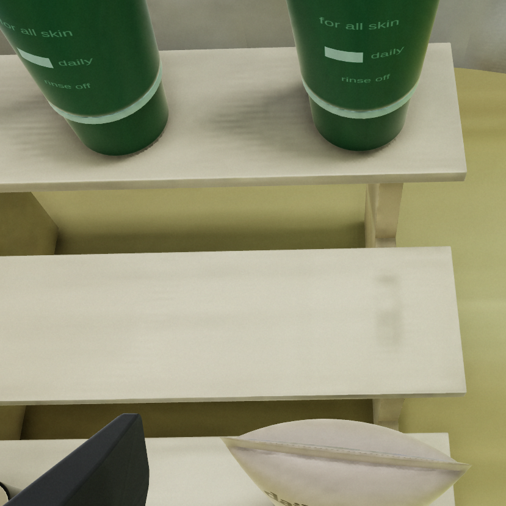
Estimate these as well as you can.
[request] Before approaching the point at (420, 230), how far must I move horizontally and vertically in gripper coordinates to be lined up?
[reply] The gripper should go 4.0 cm right and 7.0 cm down.
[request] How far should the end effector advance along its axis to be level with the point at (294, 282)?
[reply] Looks like 11.4 cm.
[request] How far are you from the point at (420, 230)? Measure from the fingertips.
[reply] It's 22.4 cm.
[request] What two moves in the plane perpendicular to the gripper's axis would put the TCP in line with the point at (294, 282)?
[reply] Move 1.3 cm left and 4.1 cm down.
